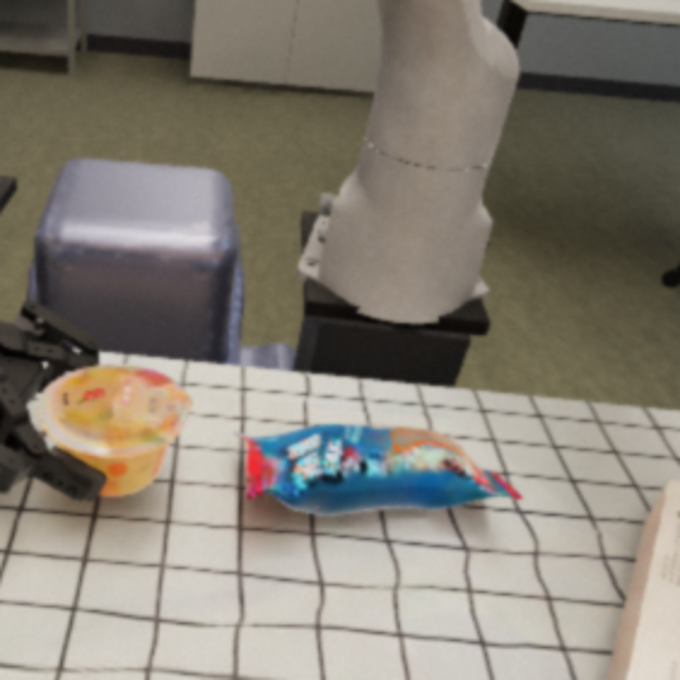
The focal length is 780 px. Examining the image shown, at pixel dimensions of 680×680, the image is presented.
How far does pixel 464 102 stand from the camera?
655 mm

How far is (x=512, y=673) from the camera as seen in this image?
449mm

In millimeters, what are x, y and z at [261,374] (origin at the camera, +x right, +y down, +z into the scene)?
(-69, 32, 644)

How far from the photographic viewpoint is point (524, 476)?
0.601m

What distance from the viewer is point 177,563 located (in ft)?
1.506

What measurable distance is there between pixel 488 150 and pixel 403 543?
34.8 cm

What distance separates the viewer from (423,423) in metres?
0.632

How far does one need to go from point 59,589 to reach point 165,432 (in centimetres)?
11.2

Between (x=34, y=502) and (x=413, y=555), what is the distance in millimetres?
249

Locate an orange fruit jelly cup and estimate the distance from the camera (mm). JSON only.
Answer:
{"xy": [95, 406], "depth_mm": 446}

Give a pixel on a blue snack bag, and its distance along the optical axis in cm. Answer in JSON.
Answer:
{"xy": [442, 469], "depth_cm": 51.9}

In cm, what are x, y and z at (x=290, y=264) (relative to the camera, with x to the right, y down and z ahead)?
(-16.9, -21.7, 239.1)

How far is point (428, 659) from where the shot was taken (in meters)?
0.444

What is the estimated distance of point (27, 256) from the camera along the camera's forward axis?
7.045 ft

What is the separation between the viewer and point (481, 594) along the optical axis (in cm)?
49.4
